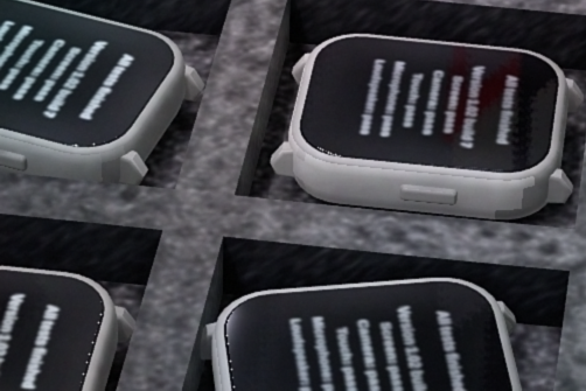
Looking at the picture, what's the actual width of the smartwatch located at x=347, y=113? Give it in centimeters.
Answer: 4.8
